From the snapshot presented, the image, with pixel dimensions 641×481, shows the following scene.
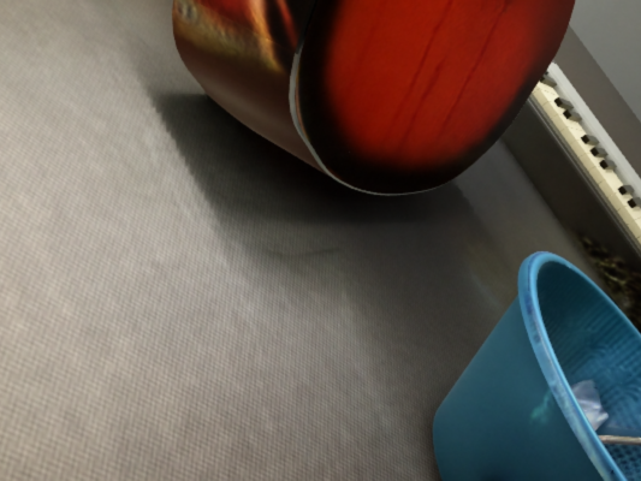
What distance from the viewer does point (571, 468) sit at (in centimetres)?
45.1

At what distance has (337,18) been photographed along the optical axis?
1.593ft

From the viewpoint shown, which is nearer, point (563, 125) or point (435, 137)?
point (435, 137)

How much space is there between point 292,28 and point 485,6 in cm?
22.3

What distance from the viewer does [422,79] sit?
61.2cm

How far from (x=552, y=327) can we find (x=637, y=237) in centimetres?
62.0

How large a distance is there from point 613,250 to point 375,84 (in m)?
0.681

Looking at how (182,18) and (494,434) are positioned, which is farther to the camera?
(182,18)

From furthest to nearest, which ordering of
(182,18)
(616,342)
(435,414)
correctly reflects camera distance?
(616,342), (435,414), (182,18)

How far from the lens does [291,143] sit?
0.560 metres

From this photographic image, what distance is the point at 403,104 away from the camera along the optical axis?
60.8 cm

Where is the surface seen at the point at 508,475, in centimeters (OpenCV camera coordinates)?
(11.2, 14.0, 48.4)

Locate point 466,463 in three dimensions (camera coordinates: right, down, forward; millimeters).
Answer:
(92, 141, 512)

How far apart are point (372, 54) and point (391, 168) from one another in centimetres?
13.1

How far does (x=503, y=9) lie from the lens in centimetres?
66.0

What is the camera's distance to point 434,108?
65.4 centimetres

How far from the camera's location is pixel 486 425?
50.0cm

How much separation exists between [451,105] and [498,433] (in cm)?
29.5

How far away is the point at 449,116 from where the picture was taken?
2.242ft

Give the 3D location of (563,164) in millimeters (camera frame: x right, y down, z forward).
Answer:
(342, -108, 1146)

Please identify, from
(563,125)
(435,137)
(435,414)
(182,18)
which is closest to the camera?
(182,18)

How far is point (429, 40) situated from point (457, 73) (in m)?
0.073

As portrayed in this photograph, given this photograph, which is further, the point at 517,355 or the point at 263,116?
the point at 263,116
